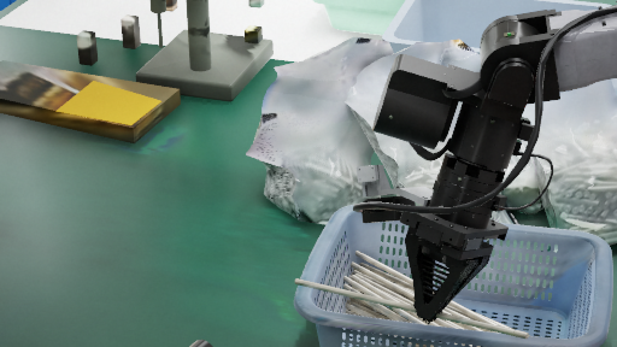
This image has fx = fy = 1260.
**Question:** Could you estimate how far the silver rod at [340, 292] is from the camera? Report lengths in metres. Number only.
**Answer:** 1.22

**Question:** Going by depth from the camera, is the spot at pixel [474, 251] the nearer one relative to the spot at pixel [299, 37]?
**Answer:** yes

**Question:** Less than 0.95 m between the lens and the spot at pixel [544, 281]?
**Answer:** no

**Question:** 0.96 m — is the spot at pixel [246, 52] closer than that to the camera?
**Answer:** no

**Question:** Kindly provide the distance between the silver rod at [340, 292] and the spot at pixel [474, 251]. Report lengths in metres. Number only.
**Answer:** 0.16

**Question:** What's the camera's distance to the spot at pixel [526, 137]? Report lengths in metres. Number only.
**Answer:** 1.12

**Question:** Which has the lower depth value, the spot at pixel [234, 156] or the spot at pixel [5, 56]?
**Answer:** spot at pixel [234, 156]

